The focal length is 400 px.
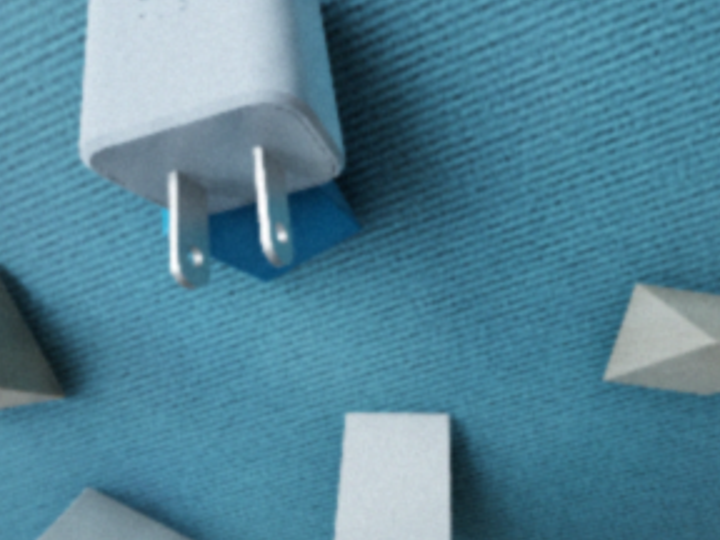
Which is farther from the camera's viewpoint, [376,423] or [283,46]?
[376,423]

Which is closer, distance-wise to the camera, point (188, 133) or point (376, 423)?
point (188, 133)

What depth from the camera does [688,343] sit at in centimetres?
6.8

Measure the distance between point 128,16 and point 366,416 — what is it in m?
0.098

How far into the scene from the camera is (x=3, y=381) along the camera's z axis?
0.369 feet

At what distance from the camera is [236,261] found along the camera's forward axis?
0.309ft

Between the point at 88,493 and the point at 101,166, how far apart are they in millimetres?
123

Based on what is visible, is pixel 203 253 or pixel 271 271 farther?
pixel 271 271

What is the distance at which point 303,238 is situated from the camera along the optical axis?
9.3 cm

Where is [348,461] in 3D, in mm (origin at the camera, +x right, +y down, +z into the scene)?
(-2, 51, 109)

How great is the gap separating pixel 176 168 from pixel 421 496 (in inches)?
3.68

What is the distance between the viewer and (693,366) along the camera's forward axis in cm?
7.5

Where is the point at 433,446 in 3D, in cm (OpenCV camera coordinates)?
(2.1, 4.8, 10.7)

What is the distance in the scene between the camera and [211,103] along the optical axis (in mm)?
50

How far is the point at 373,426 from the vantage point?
0.112 meters

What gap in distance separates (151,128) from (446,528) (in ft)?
0.343

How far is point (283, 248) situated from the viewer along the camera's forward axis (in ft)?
0.180

